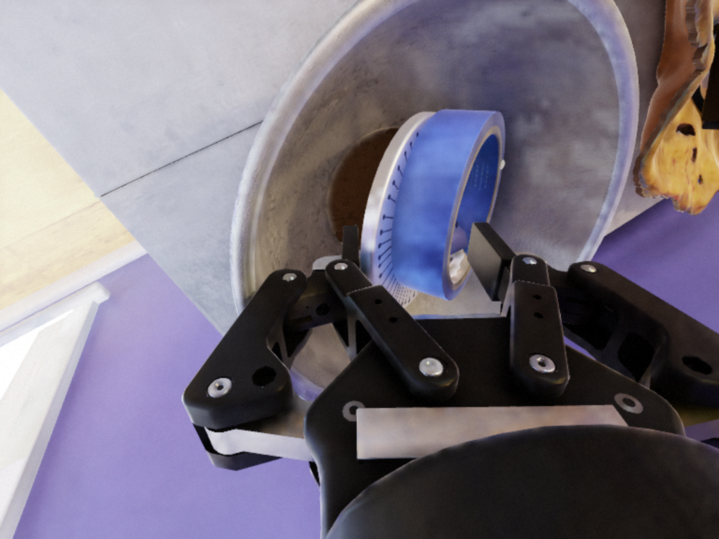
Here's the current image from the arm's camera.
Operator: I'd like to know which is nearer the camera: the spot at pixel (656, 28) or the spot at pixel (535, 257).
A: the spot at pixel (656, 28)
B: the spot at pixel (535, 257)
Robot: B
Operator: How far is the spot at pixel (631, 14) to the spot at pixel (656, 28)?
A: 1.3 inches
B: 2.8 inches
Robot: A
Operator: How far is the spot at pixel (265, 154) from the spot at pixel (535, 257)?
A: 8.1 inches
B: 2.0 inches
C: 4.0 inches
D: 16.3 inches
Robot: C
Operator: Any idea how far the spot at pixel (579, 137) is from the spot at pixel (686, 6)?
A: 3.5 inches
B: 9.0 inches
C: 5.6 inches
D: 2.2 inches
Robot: A
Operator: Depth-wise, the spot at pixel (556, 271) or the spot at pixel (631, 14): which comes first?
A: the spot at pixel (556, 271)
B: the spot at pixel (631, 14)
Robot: A
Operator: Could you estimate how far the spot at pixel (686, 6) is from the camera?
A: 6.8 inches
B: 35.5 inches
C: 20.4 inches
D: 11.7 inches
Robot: A
